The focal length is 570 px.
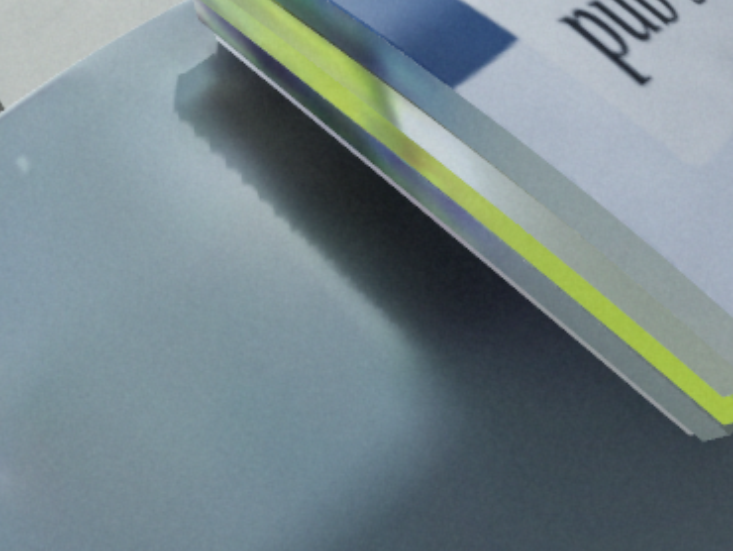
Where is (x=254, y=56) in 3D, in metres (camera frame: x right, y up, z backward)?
(-0.046, 0.086, -0.214)

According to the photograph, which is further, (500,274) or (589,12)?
(500,274)

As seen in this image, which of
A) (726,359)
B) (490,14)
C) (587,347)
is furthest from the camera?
(587,347)

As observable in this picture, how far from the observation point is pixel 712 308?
11.6 centimetres

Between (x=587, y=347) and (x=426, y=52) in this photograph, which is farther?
(x=587, y=347)

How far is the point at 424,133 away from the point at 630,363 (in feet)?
0.31

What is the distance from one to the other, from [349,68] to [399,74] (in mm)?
23

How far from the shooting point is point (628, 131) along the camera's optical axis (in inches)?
5.16

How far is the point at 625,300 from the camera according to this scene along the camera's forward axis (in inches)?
5.56

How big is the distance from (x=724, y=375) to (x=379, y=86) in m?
0.13

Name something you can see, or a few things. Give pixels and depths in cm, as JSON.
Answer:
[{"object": "notebook", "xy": [593, 326], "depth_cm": 16.6}]

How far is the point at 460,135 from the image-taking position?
0.481 feet

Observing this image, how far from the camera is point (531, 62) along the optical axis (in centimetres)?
13.9

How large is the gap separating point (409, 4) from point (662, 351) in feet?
0.41

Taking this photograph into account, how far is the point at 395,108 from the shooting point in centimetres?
16.1

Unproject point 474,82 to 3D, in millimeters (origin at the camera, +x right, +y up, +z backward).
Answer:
(27, 49, -136)

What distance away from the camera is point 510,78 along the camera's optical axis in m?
0.14

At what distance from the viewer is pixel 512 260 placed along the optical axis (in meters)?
0.18
